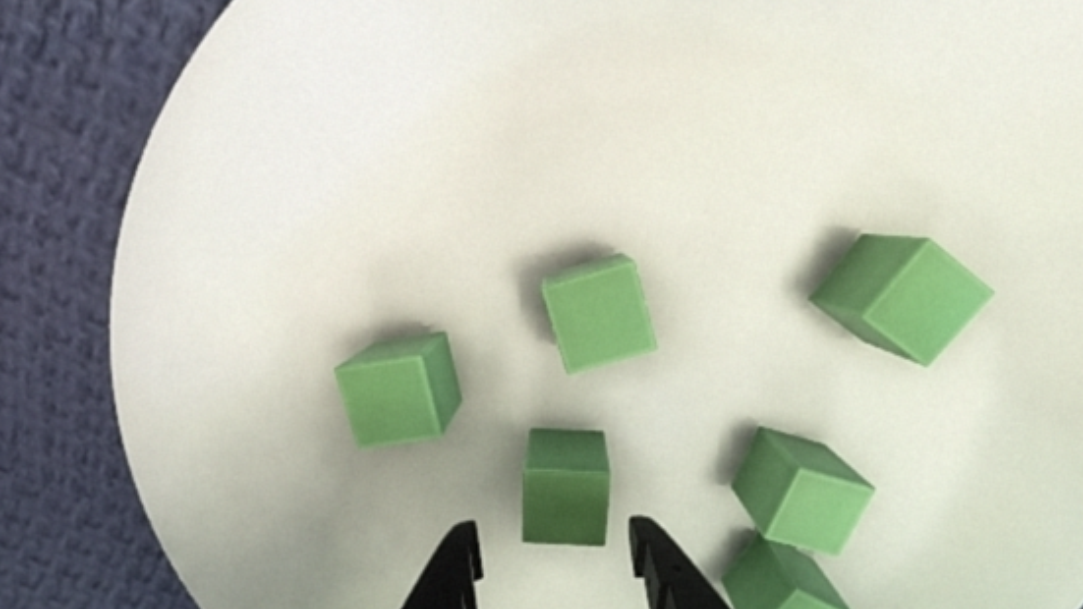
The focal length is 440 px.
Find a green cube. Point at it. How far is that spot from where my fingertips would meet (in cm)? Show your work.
Where the fingertips would meet: at (573, 521), depth: about 9.9 cm
Green cube: at (557, 490), depth: about 10.2 cm
Forward = object depth - fingertip depth = 10.2 - 9.9 = 0.3 cm
Right of the fingertips: about -0.4 cm
Down from the fingertips: about -0.6 cm
Straight-line distance = sqrt(forward^2 + right^2 + down^2) = sqrt(0.3^2 + (-0.4)^2 + (-0.6)^2) = 0.8 cm
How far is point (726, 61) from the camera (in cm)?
9.9
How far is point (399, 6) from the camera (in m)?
0.088
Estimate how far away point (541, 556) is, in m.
0.132
